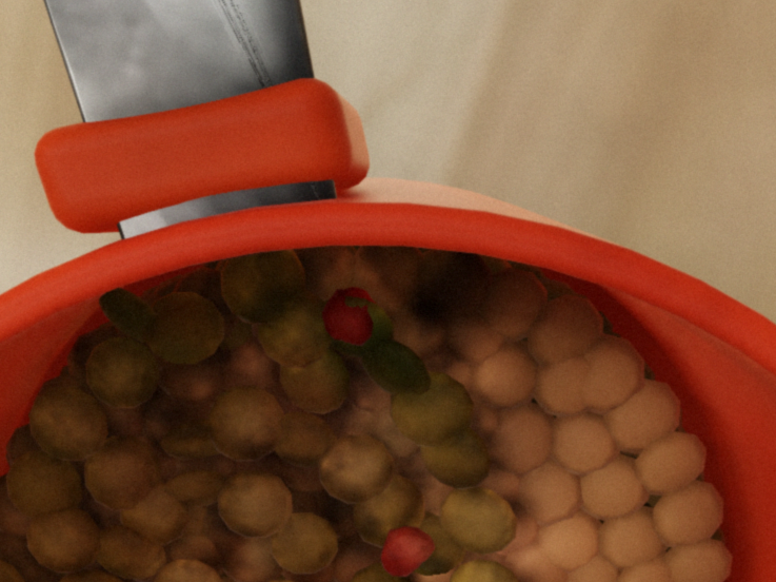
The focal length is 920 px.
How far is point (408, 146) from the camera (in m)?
0.123
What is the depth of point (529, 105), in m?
0.122
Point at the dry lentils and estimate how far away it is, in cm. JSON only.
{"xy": [583, 444], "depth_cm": 7.3}
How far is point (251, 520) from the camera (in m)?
0.073
